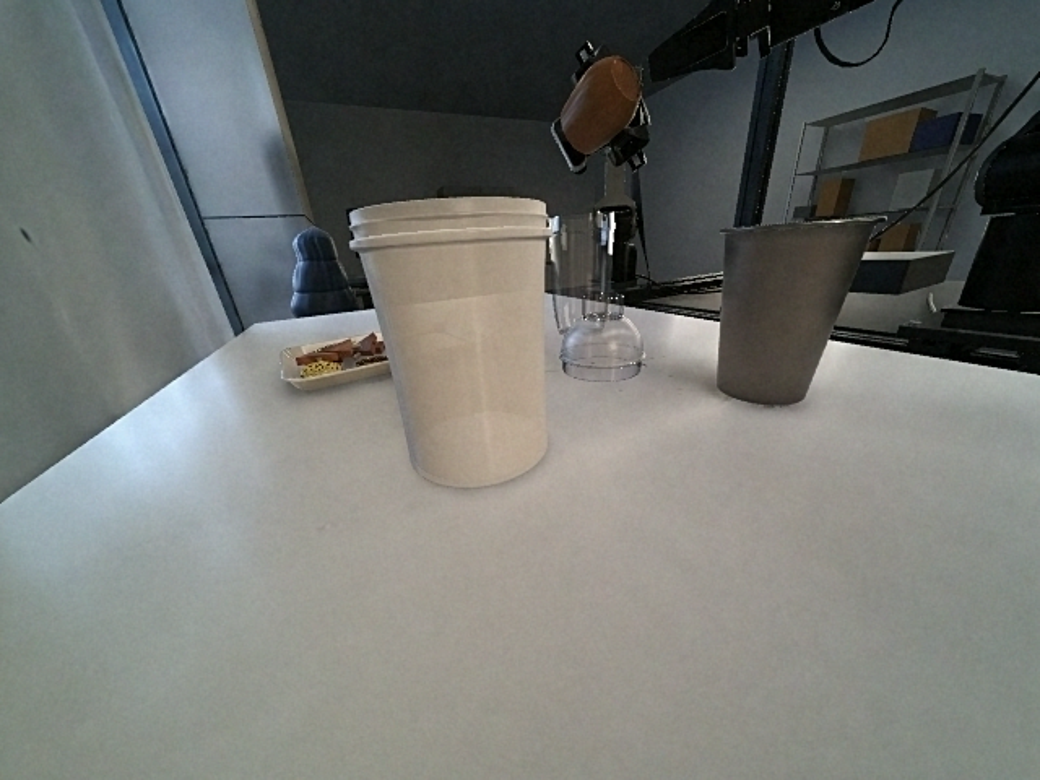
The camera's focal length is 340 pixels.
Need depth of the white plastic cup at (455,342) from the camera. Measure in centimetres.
Looking through the camera, the white plastic cup at (455,342) is about 15.6 cm away.
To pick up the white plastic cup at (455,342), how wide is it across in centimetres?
The estimated width of the white plastic cup at (455,342) is 8.3 cm.
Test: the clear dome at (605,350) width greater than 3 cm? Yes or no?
yes
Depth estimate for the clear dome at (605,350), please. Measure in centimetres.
The clear dome at (605,350) sits 31.2 cm from the camera.
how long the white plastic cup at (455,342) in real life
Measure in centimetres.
Tip to tip, the white plastic cup at (455,342) measures about 13.9 cm.
